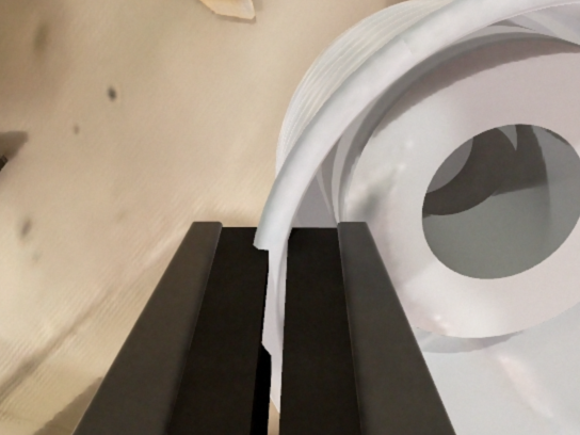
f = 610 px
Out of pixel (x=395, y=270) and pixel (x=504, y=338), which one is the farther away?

pixel (x=504, y=338)

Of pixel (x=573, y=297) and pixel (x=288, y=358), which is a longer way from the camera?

pixel (x=573, y=297)

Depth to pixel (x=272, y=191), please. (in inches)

3.3 in

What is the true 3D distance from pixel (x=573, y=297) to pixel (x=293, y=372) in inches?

2.7 in

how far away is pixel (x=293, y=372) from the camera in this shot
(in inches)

2.5 in

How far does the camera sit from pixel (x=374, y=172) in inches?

3.7 in

